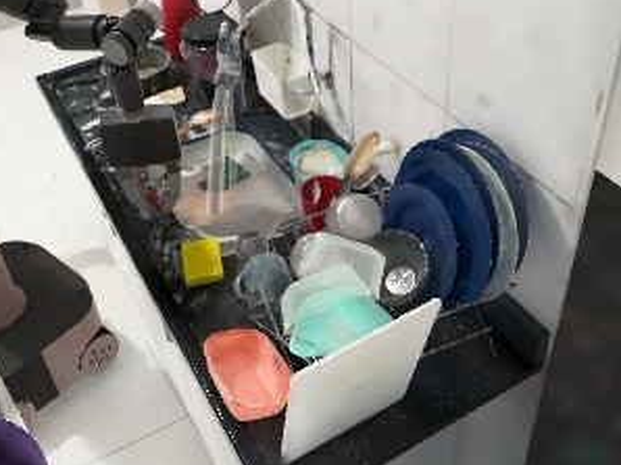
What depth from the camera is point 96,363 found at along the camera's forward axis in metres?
2.303

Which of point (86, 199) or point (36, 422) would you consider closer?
point (36, 422)

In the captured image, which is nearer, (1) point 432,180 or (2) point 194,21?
(1) point 432,180

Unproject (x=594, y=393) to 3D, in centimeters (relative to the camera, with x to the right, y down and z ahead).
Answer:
(74.9, 42.8, 217.1)

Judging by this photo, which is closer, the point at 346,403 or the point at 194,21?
the point at 346,403

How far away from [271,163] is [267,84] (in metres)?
0.181

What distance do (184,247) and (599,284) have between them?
1454 millimetres

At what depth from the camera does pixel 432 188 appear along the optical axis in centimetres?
123.9

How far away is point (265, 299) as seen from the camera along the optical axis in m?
1.256

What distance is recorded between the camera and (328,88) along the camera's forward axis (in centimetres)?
167.0

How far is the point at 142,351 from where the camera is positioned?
2.333m

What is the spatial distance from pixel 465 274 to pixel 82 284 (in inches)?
52.95

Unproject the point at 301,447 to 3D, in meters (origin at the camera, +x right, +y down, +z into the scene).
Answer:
(-0.017, 0.322, 1.169)

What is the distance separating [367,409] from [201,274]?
0.441m

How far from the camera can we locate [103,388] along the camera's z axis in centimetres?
223.4

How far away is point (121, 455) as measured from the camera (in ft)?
6.783

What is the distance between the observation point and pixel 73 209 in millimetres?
2854
